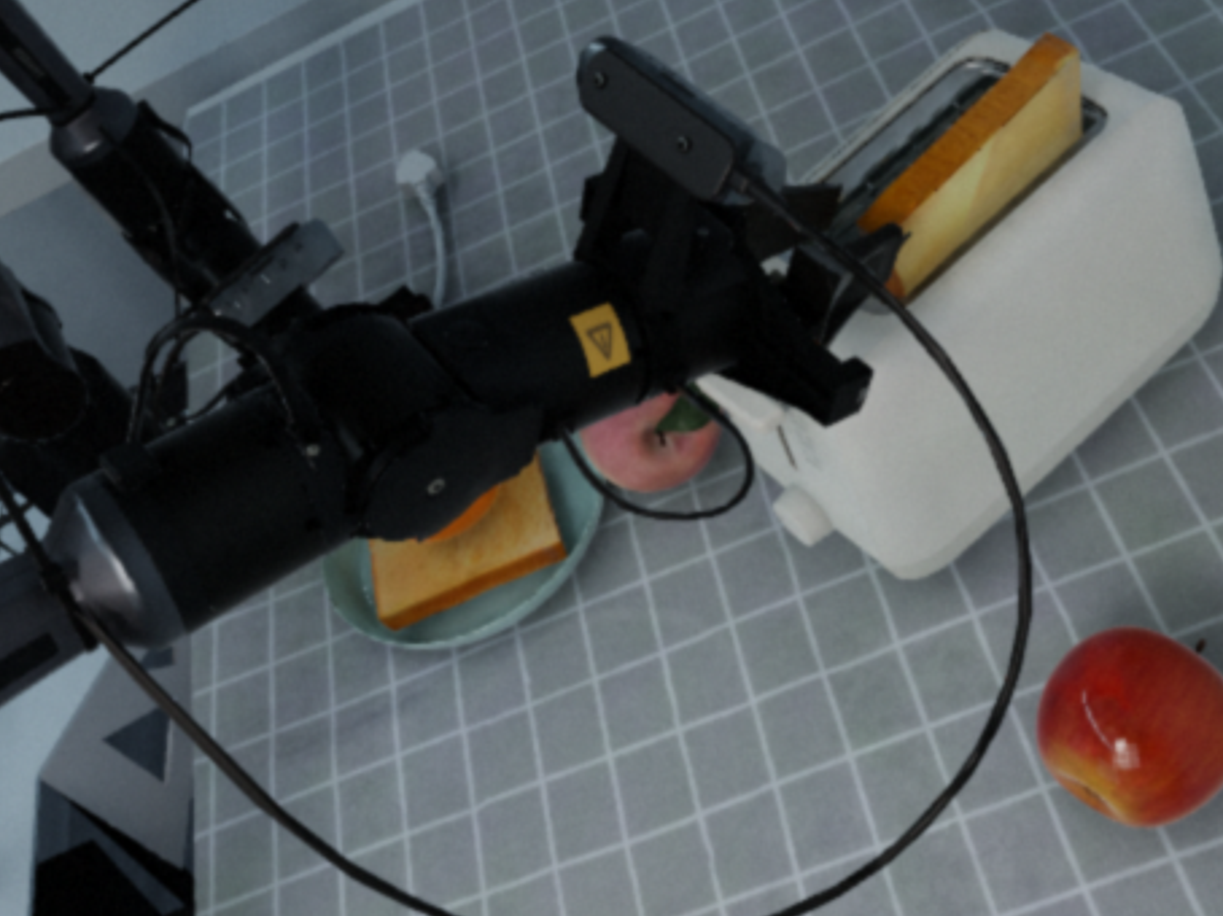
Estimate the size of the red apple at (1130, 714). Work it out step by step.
Real size ~ 7.8 cm
Opposite edges: (1086, 638), (1189, 813)
Apparent size = sqrt((1189 - 1086)**2 + (813 - 638)**2) = 203 px
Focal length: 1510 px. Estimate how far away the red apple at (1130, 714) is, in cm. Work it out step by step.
Depth = focal length * real size / apparent size = 1510 * 7.8 / 203 = 58.0 cm
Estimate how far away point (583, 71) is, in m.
0.526
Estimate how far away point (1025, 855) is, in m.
0.654
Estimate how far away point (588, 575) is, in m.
0.841
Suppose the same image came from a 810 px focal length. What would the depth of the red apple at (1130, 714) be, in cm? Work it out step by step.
Depth = focal length * real size / apparent size = 810 * 7.8 / 203 = 31.1 cm
